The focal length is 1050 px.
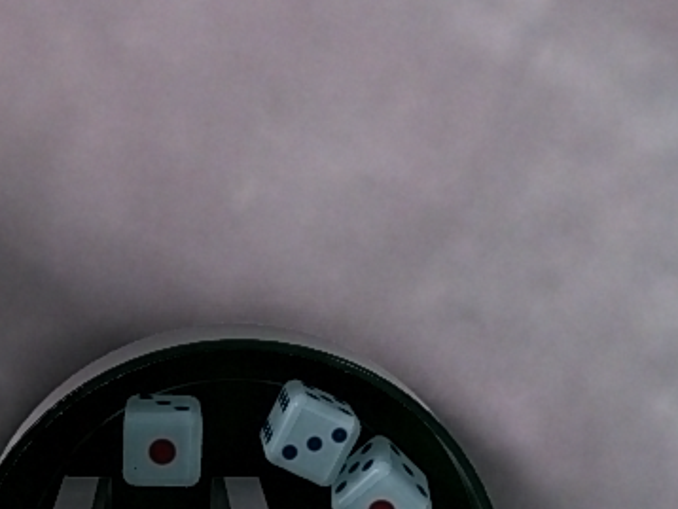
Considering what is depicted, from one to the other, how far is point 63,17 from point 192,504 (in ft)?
0.254

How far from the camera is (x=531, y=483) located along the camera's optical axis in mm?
175

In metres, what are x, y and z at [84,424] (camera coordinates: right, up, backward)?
(-0.039, -0.026, -0.156)

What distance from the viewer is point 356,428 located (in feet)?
0.503

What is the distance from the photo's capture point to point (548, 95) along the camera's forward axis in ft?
0.545

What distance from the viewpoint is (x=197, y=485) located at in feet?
0.532

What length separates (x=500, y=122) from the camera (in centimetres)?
16.5

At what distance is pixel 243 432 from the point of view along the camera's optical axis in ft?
0.532

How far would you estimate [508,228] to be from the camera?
0.168 m

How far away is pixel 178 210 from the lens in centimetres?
15.9

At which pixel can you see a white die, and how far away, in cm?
(366, 492), 15.4 cm

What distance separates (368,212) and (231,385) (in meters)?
0.034

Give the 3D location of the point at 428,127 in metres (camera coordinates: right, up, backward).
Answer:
(0.013, 0.019, -0.164)
